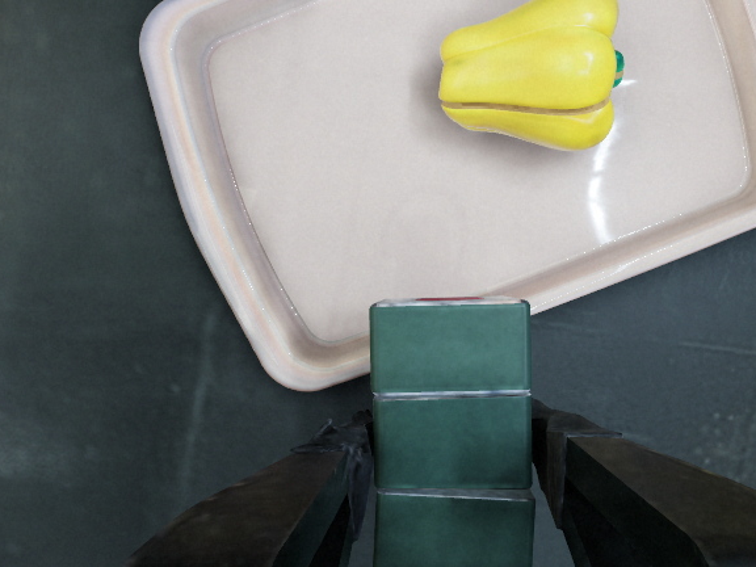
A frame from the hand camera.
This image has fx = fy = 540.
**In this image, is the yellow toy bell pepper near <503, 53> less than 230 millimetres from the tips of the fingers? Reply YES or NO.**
YES.

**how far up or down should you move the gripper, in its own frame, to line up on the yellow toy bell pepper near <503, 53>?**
Up by 92 millimetres.

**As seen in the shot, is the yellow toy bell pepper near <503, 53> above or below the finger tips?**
Above.

